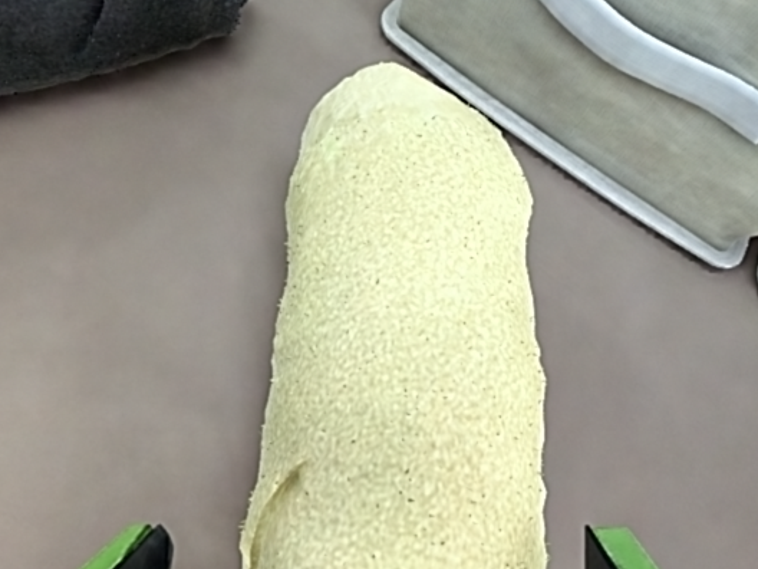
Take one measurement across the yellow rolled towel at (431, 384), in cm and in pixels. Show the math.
Actual size ≈ 7.3 cm
Edges: (271, 387), (545, 383)
Apparent size = √((545 − 271)² + (387 − 383)²) = 274 px
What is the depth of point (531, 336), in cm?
16.5
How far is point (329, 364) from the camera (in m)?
0.143
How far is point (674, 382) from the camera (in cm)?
25.3
